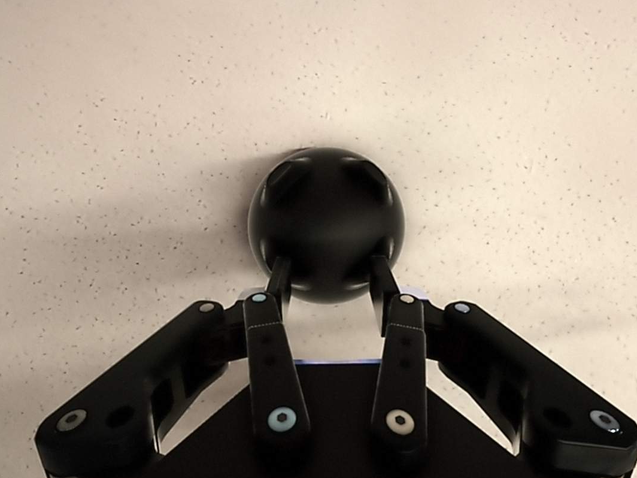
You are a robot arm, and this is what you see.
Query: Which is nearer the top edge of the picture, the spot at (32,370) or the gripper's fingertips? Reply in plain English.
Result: The gripper's fingertips are nearer the top of the picture than the spot at (32,370).
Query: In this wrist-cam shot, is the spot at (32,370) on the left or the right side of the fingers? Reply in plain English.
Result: Aligning the TCP with the spot at (32,370) requires a shift to the left.
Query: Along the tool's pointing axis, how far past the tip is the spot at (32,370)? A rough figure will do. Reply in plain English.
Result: Projected onto the approach axis, the distance from the fingertips to the spot at (32,370) comes to 5 centimeters.
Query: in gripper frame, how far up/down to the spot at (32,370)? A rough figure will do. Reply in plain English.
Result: In the gripper's frame, the vertical correction needed to align with the spot at (32,370) is 11 centimeters down.
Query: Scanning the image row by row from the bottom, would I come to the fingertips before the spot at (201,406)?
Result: No.
